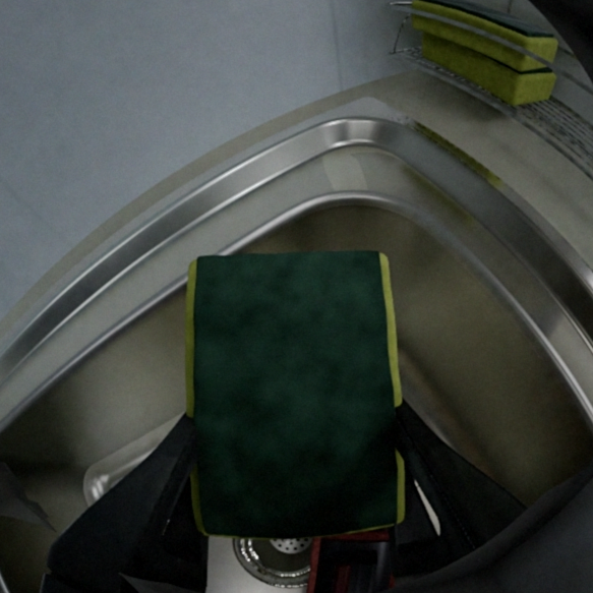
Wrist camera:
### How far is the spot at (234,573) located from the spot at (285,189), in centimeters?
~39.2 centimetres

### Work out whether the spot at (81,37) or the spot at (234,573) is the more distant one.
the spot at (234,573)

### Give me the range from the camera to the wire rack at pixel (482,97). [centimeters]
~14.3 centimetres

